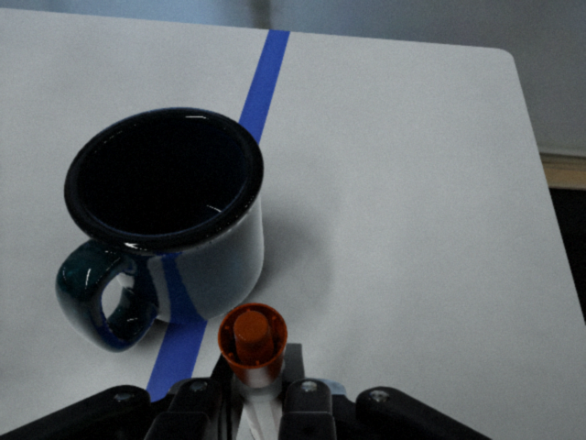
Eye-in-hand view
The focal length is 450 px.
Is the dark teal mug at (179, 267) less than 0.4 m out from the lens?
(a) Yes
(b) No
-> a
How far off is the surface at (406, 224) from whoever took this picture?
(a) 0.155 m
(b) 0.331 m
(c) 0.709 m
(d) 0.072 m
-> b
Which is closer to where the photo was taken from, the surface at (555, 402) or the surface at (504, 116)?
(a) the surface at (555, 402)
(b) the surface at (504, 116)
-> a
In this picture, how far from the camera is the surface at (171, 110)?
(a) 0.121 m
(b) 0.264 m
(c) 0.577 m
-> b
Depth of the surface at (323, 332) from the viewer?
(a) 0.174 m
(b) 0.446 m
(c) 0.279 m
-> c
Calculate the distance from the surface at (323, 332) to the dark teal mug at (179, 267).
(a) 0.223 m
(b) 0.104 m
(c) 0.049 m
-> b
